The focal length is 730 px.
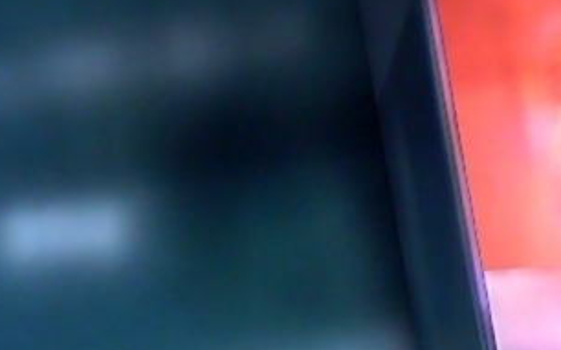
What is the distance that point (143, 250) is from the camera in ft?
2.90

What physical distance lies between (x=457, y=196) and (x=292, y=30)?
0.45 metres

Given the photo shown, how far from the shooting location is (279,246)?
0.88 metres

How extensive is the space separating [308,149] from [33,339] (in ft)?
1.31

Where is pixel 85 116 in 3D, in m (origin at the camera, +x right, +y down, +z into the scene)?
(-0.232, -0.070, 0.884)

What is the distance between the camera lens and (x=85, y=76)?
2.899ft

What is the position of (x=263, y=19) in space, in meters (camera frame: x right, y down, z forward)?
(-0.020, -0.189, 0.880)

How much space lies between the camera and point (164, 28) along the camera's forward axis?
882 millimetres

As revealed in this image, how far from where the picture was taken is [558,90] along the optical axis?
2.233 feet

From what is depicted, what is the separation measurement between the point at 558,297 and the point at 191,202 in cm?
43.1

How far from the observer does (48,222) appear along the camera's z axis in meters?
0.89

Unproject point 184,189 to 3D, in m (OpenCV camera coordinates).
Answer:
(-0.115, 0.018, 0.884)

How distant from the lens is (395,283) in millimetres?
882

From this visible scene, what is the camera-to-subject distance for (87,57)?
88.3 cm

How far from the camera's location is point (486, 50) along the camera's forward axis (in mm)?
681
